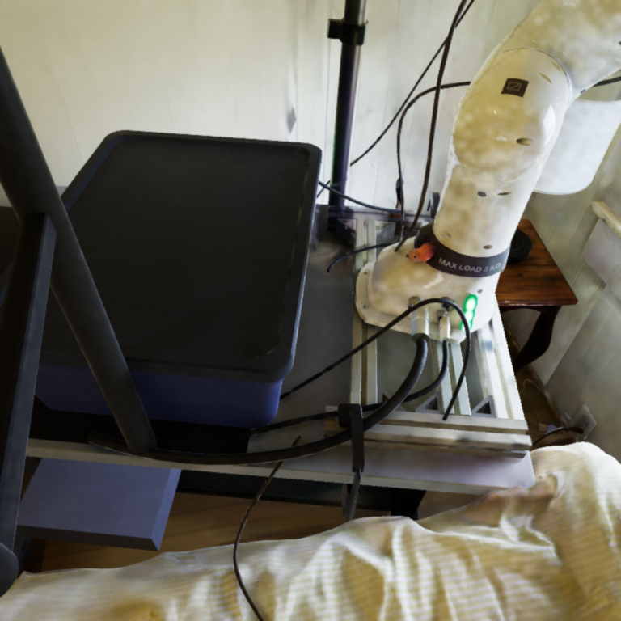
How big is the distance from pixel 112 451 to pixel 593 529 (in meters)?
0.603

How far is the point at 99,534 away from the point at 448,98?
140.5 centimetres

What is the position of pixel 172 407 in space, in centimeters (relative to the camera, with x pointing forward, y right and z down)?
(66.4, -18.2, 12.8)

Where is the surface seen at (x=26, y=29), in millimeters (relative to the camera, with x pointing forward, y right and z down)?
(1064, -603, -596)

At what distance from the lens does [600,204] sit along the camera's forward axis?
1.330 m

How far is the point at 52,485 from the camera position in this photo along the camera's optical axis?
123.8 centimetres

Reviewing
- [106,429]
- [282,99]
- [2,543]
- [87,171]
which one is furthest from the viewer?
[282,99]

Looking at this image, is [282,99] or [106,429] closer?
[106,429]

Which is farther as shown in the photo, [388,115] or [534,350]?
[534,350]

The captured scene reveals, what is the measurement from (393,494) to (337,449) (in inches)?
30.43

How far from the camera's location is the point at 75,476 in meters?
1.255

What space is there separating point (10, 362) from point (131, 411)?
0.322m

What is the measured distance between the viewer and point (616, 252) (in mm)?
1319

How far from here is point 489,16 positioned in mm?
1219

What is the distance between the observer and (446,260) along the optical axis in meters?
0.703

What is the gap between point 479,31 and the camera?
1.240 meters

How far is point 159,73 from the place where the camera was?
1174 millimetres

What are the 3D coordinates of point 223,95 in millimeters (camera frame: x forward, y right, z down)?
(1237, -214, -531)

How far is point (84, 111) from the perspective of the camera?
3.954 feet

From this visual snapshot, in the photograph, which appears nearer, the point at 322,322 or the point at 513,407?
the point at 513,407

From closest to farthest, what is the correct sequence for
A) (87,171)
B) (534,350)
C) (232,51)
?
1. (87,171)
2. (232,51)
3. (534,350)

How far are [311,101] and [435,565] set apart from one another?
1101 millimetres

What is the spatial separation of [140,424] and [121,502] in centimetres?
72.2
